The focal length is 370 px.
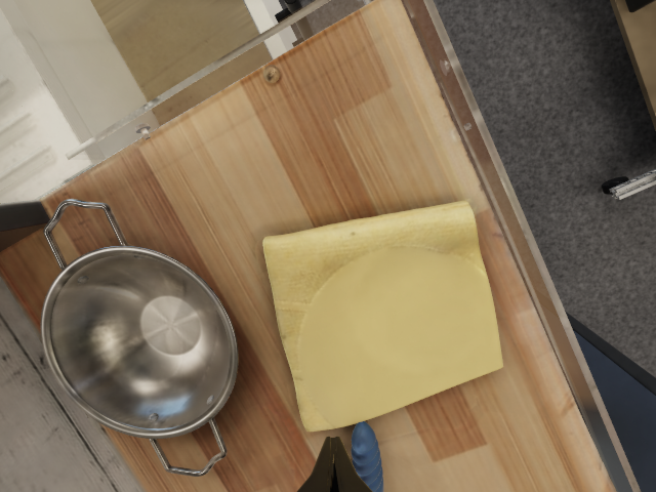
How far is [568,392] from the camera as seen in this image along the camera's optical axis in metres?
0.188

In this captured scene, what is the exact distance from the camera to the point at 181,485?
226 mm

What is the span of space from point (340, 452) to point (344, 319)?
0.060 m

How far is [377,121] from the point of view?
0.170 metres

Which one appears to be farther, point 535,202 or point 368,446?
point 535,202

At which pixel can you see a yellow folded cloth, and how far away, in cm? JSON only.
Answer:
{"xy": [428, 294], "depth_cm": 17.8}

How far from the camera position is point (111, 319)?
199mm

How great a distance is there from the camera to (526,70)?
693 millimetres

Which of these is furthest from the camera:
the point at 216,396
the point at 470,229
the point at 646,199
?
the point at 646,199

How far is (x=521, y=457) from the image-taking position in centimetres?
19.9

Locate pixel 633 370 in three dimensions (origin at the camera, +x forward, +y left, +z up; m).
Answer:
(0.457, -0.373, -0.152)

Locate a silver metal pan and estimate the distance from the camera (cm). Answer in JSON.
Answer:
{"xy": [161, 382], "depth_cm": 20.3}

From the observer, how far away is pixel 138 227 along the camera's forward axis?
193mm

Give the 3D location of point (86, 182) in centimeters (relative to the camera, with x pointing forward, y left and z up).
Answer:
(19.1, 12.3, 3.2)

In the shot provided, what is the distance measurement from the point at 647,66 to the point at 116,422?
2.715ft

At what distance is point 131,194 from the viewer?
19.0 centimetres

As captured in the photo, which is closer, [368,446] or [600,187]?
[368,446]

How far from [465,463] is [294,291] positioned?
13.4 centimetres

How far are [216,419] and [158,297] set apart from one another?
78 mm
